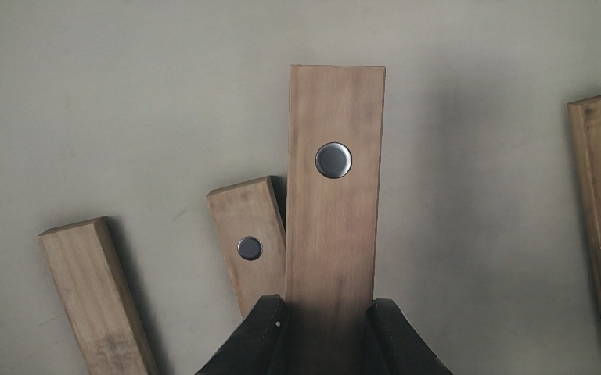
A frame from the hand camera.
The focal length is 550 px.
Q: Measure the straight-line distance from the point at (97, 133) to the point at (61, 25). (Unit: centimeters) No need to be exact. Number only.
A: 3
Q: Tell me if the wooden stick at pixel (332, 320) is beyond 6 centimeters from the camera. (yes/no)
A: yes
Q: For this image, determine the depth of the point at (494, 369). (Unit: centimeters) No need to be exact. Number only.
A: 16
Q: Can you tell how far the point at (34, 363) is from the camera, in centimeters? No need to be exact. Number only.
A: 17
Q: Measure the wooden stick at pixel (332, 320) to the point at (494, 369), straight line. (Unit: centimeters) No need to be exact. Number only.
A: 8
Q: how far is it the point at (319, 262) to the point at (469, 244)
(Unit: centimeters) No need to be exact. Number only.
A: 6
